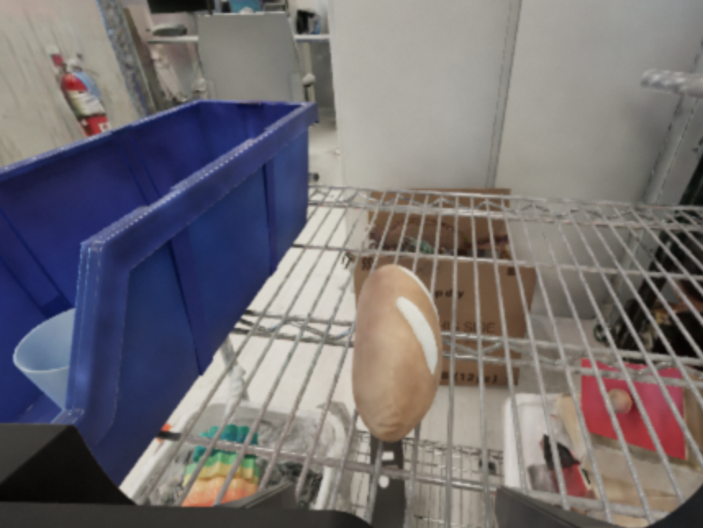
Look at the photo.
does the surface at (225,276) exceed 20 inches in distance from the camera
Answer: nope
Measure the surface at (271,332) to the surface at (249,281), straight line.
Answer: 2.0 inches
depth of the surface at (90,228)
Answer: 12.1 inches
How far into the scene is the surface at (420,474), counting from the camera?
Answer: 8.3 inches
